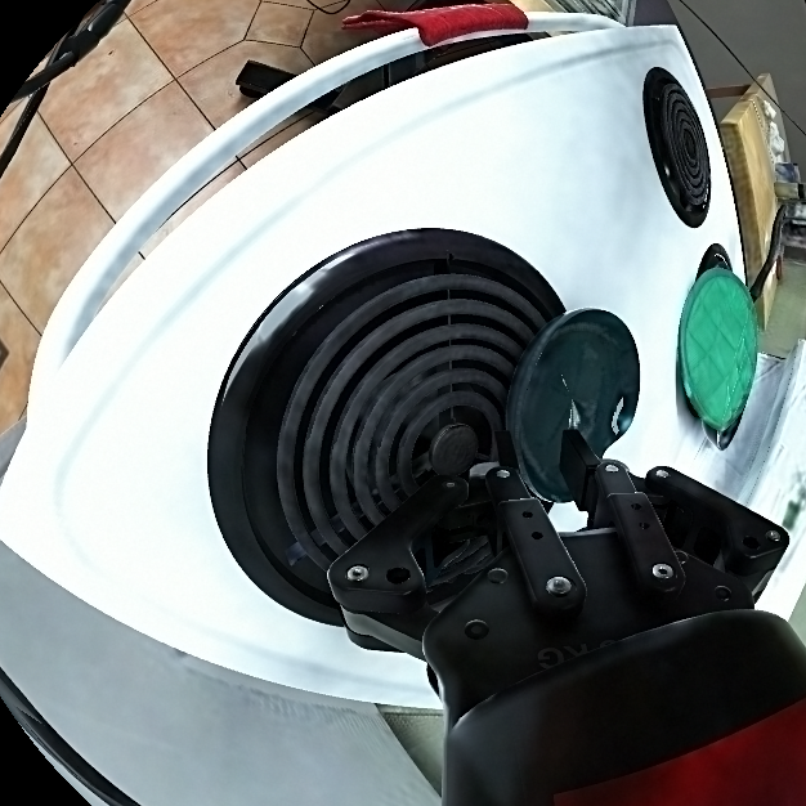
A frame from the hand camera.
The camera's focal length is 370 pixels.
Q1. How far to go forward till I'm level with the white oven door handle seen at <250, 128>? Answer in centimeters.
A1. 3.7 centimetres.

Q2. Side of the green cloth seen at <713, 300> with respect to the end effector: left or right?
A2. Right.

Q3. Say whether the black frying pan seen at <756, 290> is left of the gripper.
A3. Nope.

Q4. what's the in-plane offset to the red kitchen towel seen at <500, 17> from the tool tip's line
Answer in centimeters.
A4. Left: 0.3 centimetres, up: 31.6 centimetres.

